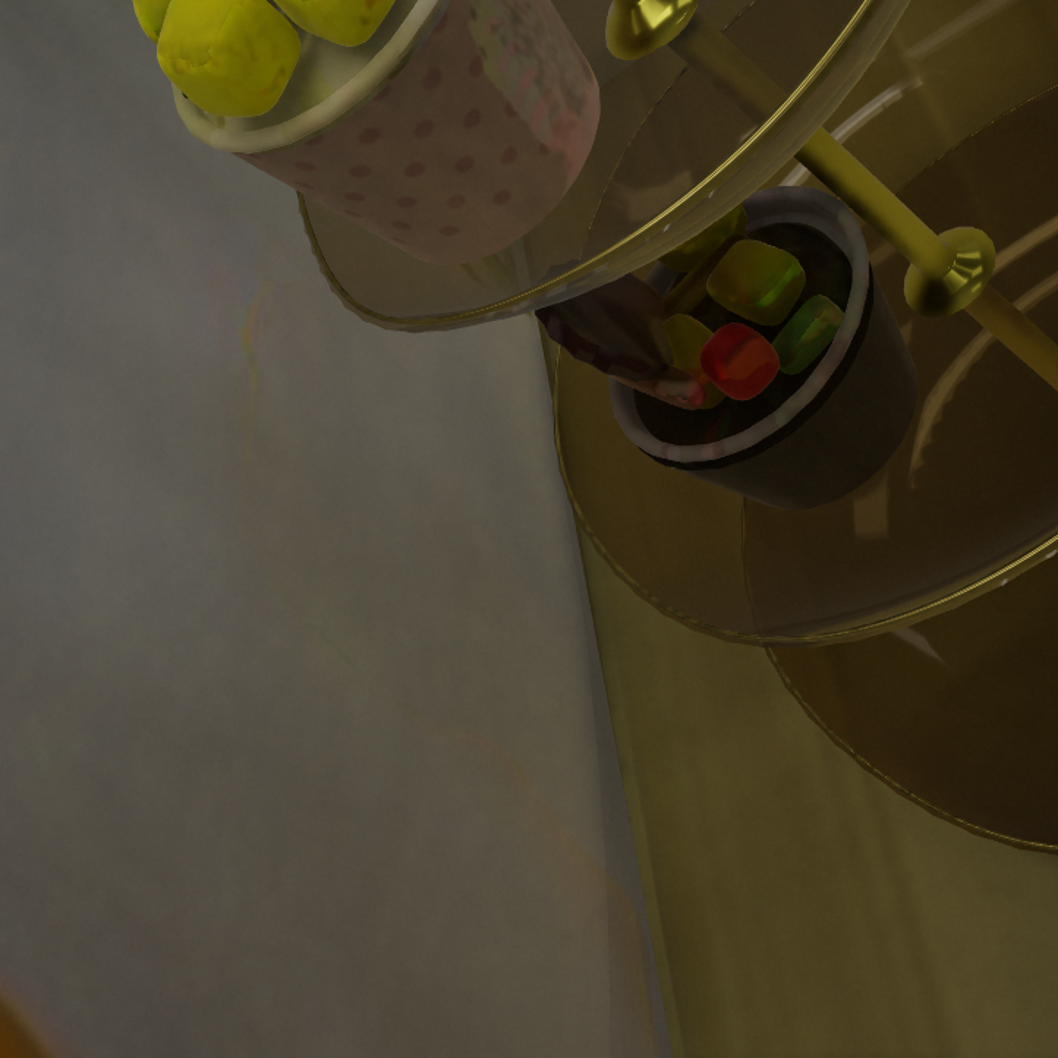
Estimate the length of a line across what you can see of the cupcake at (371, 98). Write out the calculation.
Physical size ≈ 7.5 cm
Edge pixels: (174, 98), (599, 98)
Size in pixels = 599 − 174 = 425 px
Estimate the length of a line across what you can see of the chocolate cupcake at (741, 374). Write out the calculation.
Physical size ≈ 6.3 cm
Edge pixels: (627, 436), (885, 297)
Size in pixels = √((885 − 627)² + (436 − 297)²) = 293 px
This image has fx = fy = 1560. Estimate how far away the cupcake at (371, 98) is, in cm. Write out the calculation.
Distance from the camera = focal length × physical size / size in pixels = 1560 × 7.5 / 425 = 27.5 cm
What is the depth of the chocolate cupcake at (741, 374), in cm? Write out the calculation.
Distance from the camera = focal length × physical size / size in pixels = 1560 × 6.3 / 293 = 33.5 cm
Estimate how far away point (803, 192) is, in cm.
34.5
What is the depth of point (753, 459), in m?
0.329
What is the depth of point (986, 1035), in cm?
39.2
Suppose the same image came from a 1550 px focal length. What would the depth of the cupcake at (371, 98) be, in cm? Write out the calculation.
Distance from the camera = focal length × physical size / size in pixels = 1550 × 7.5 / 425 = 27.4 cm
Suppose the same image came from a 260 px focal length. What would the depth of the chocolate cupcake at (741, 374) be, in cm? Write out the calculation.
Distance from the camera = focal length × physical size / size in pixels = 260 × 6.3 / 293 = 5.6 cm
